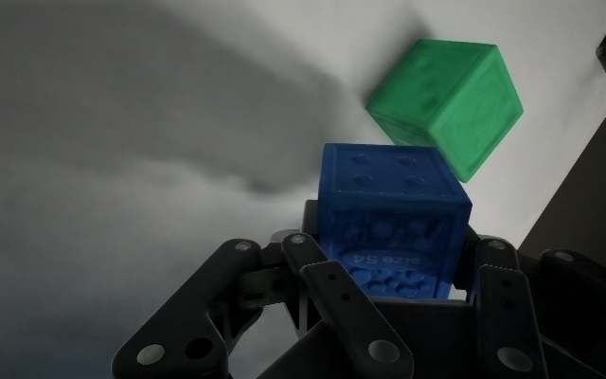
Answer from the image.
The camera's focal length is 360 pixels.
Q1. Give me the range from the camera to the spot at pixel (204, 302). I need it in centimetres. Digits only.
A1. 9.1

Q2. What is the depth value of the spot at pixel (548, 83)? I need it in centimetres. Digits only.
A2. 29.5

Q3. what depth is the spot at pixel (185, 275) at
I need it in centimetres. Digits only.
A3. 20.2

